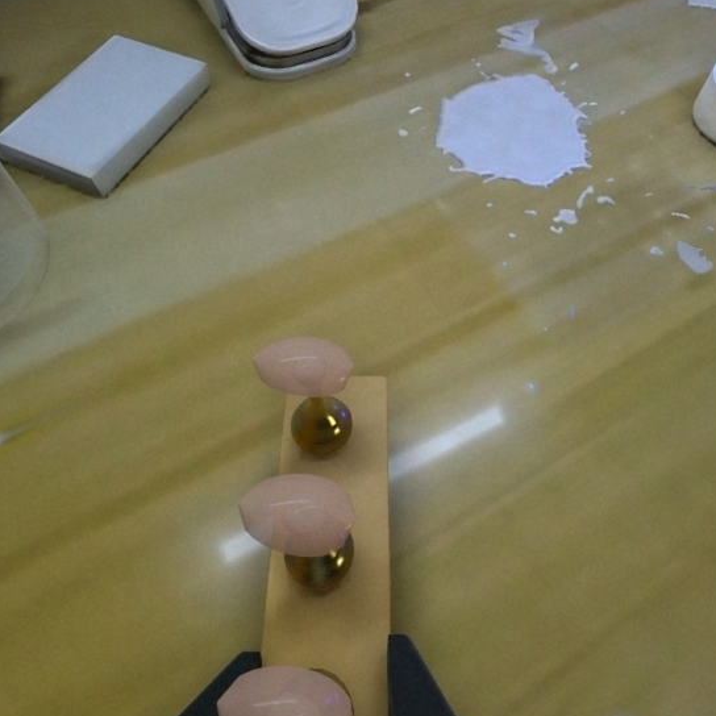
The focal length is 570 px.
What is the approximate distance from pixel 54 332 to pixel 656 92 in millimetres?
210

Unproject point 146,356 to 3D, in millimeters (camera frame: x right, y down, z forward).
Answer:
(-53, -1, 146)

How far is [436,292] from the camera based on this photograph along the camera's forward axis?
15.2 cm

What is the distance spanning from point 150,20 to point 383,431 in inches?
8.28

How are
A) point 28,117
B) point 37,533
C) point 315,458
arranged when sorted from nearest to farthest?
point 315,458
point 37,533
point 28,117

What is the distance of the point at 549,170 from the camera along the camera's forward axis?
17.3 cm

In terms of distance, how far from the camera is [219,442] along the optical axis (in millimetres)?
134

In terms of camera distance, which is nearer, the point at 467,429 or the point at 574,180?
the point at 467,429

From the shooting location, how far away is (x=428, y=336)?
0.146 m

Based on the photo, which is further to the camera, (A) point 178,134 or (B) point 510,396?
(A) point 178,134

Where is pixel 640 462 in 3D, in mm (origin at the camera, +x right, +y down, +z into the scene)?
(64, 23, 129)

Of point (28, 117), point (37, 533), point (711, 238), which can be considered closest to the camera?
point (37, 533)

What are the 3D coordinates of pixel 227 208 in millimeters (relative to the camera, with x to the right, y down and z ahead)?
(-40, -46, 170)

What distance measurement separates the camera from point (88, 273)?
0.159 m

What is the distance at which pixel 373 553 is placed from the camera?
9.5 centimetres

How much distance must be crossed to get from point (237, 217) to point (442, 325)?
0.070m

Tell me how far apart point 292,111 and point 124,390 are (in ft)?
0.367

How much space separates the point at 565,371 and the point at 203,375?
0.090m

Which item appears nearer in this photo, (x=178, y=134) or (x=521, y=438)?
(x=521, y=438)

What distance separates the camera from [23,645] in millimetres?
116

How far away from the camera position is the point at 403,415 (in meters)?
0.136

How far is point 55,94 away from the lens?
184mm

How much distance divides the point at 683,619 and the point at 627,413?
4.3 cm
